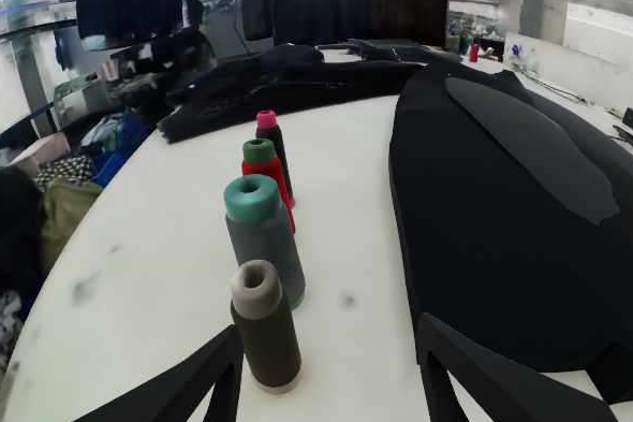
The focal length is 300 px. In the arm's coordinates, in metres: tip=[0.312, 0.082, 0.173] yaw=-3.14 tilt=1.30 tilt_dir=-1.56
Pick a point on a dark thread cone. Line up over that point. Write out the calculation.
Dark thread cone: pixel (260, 294)
Where the gripper would land: (336, 411)
Error right in the image: about -0.032 m
Error up in the image: about 0.024 m
Image right, in the arm's axes = (cos(yaw), sin(yaw)) = (cos(-3.14), sin(-3.14)) = (-1.000, -0.002)
Image up, in the arm's axes = (-sin(yaw), cos(yaw)) = (0.002, -1.000)
Move = error right * image right + error up * image up = -0.032 * (-1.000, -0.002) + 0.024 * (0.002, -1.000) = (0.032, -0.024) m
Target = tip + move = (0.312, 0.082) + (0.032, -0.024) = (0.344, 0.058) m
Distance to move = sqrt(0.032^2 + (-0.024)^2) = 0.040 m
Lined up before the move (within 0.02 m)? 0.040 >= 0.02, so no
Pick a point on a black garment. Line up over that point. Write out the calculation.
Black garment: pixel (563, 165)
Where the gripper would land: (336, 411)
Error right in the image: about 0.336 m
Error up in the image: about 0.247 m
Image right, in the arm's axes = (cos(yaw), sin(yaw)) = (cos(-3.14), sin(-3.14)) = (-1.000, -0.002)
Image up, in the arm's axes = (-sin(yaw), cos(yaw)) = (0.002, -1.000)
Move = error right * image right + error up * image up = 0.336 * (-1.000, -0.002) + 0.247 * (0.002, -1.000) = (-0.336, -0.248) m
Target = tip + move = (0.312, 0.082) + (-0.336, -0.248) = (-0.024, -0.166) m
Distance to move = sqrt((-0.336)^2 + (-0.248)^2) = 0.418 m
Lined up before the move (within 0.02 m)? 0.418 >= 0.02, so no
